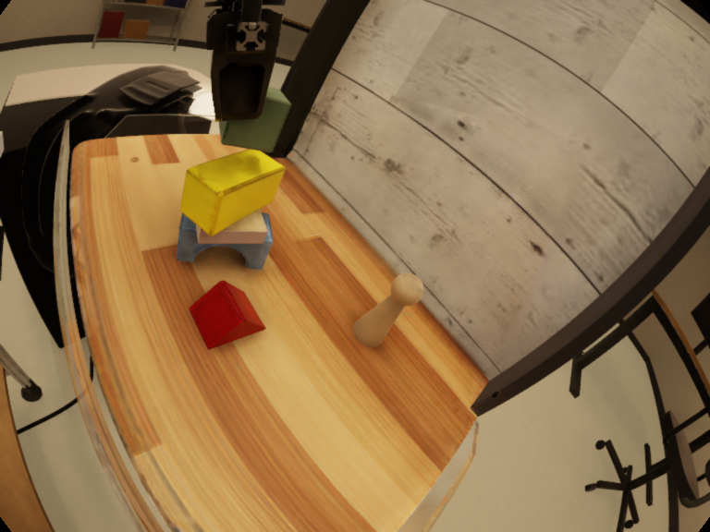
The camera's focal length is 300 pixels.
What's the length of the vector from the yellow block at column 241, row 181 to the natural wood square block at column 243, row 230 (cm)? Just the number. Answer: 3.1
What's the length of the vector from the point at column 325, row 255 to the red block at column 214, row 310 (cm)? Just the number. Answer: 11.6
What's the length of the vector from the point at column 266, row 376 to the point at column 226, row 310 (cm)? Just the number. Answer: 4.2
What's the length of the vector from the point at column 314, row 412 to the point at column 126, row 254 (cm)? Just the number. Answer: 15.2
What's the length of the vector from the point at column 395, row 454 to the point at column 194, row 211 (cm)? Just the number. Answer: 17.7
